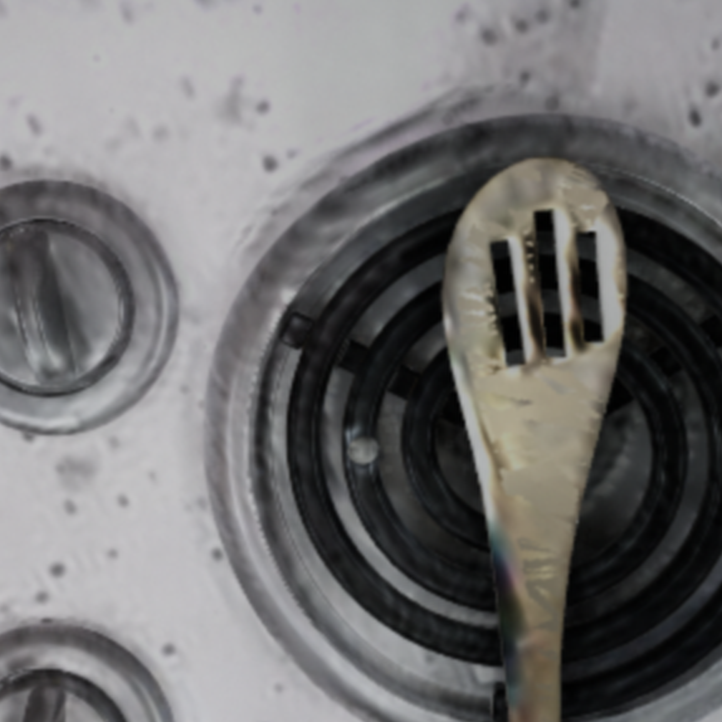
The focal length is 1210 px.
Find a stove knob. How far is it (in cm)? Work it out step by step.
Pixel: (26, 298)
Edges: (49, 222), (49, 392)
Size in the image = 392 - 222 = 170 px
Real size: about 3.5 cm
Depth = focal length * real size / size in the image = 1210 * 3.5 / 170 = 24.9 cm
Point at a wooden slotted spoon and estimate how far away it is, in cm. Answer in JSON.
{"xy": [529, 481], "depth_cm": 23.3}
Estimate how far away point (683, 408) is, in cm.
24.8
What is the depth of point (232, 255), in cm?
25.5
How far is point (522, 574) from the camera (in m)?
0.233
